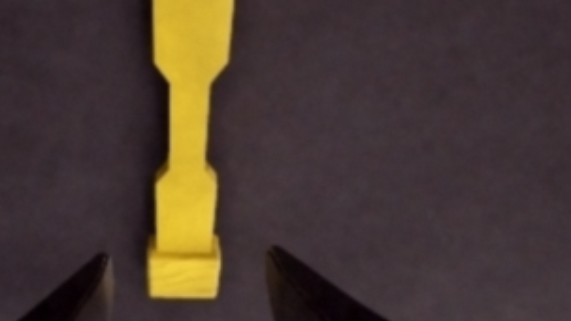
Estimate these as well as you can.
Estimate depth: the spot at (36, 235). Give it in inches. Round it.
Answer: Around 6 inches.
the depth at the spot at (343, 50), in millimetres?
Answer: The spot at (343, 50) sits about 132 millimetres away.
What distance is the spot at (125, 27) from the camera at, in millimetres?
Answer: 116 millimetres, roughly.
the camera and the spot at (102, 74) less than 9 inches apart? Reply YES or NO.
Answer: YES
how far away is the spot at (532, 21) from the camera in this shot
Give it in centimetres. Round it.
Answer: Around 14 centimetres.
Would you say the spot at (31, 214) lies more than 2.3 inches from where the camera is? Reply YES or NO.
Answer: YES
